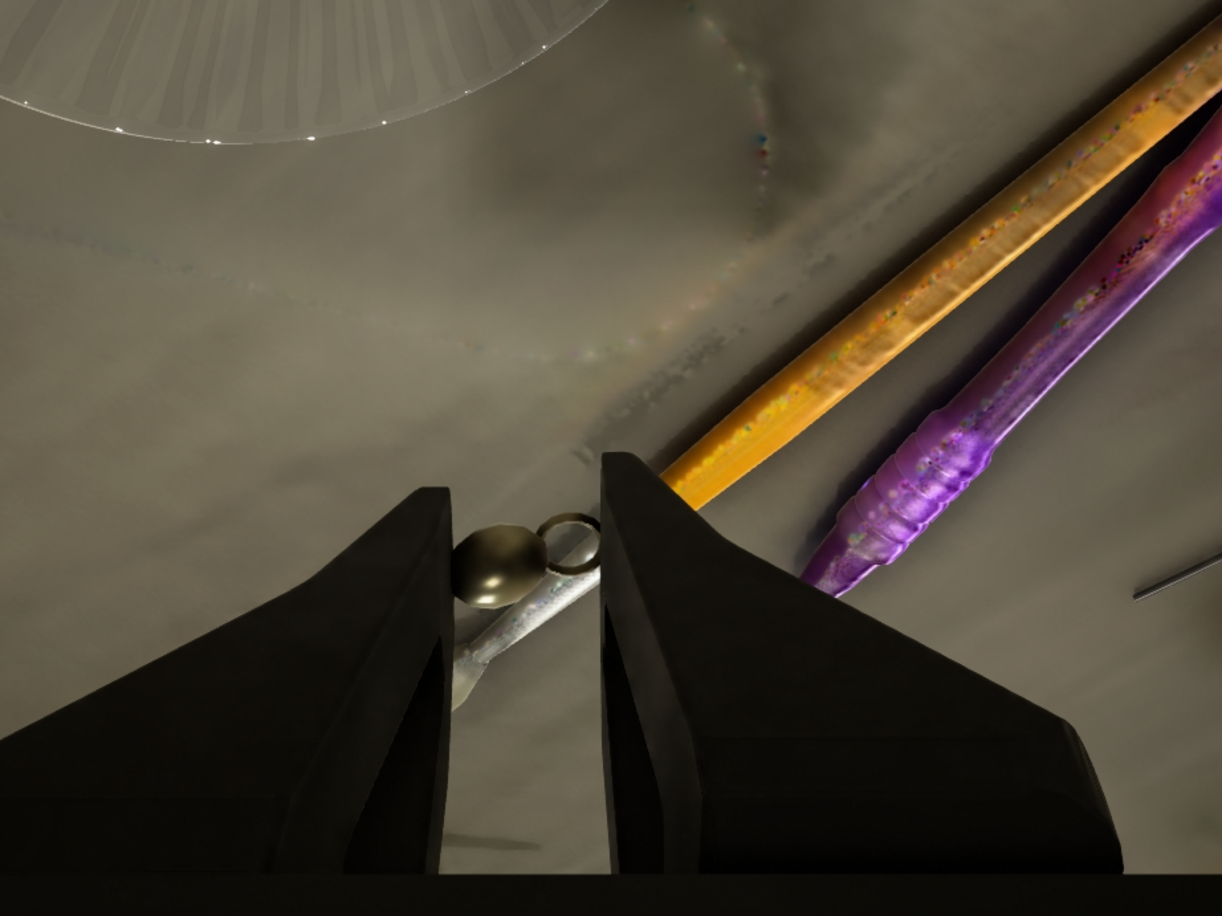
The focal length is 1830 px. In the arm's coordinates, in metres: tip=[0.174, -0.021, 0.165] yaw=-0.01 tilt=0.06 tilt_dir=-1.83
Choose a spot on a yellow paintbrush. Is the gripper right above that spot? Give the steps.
Yellow paintbrush: at (689, 475)
Where the gripper would land: (549, 121)
Offset right in the image ≈ 0.019 m
Offset up in the image ≈ -0.050 m
Image right, in the arm's axes = (cos(yaw), sin(yaw)) = (cos(-0.01), sin(-0.01)) = (1.000, -0.010)
Image up, in the arm's axes = (-sin(yaw), cos(yaw)) = (0.010, 1.000)
Move = offset right × image right + offset up × image up = 0.019 × (1.000, -0.010) + (-0.050) × (0.010, 1.000) = (0.018, -0.050) m
New position = tip + move = (0.174, -0.021) + (0.018, -0.050) = (0.192, -0.071) m
Distance to move = √(0.018² + (-0.050)²) = 0.053 m
Lined up (within 0.02 m)? 0.053 ≥ 0.02, so no
